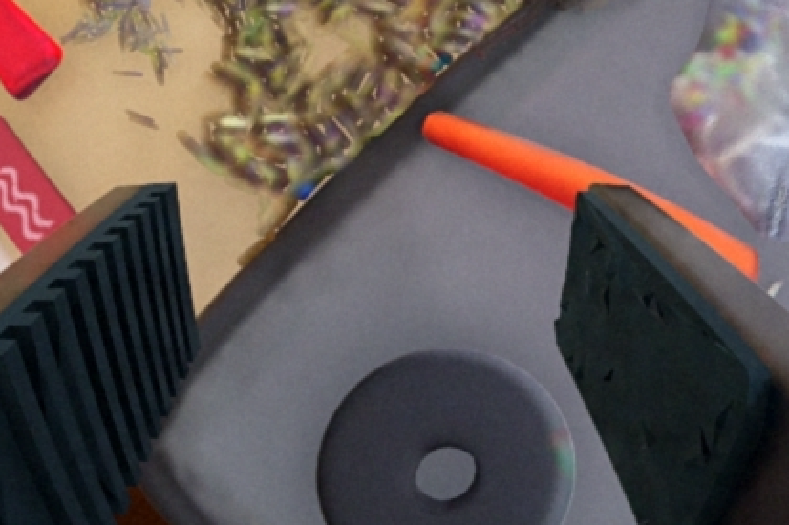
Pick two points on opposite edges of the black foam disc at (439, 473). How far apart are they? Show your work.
Actual span ~ 6.2 cm
Opposite edges: (315, 473), (575, 473)
Span in the image = 575 - 315 = 260 px
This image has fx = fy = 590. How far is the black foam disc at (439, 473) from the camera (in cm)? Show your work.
Distance = focal length * actual span / span in the image = 590 * 6.2 / 260 = 14.1 cm
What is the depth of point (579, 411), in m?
0.148
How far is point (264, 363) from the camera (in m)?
0.150
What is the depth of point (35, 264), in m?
0.047
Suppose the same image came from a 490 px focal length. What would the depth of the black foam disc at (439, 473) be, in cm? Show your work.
Distance = focal length * actual span / span in the image = 490 * 6.2 / 260 = 11.7 cm
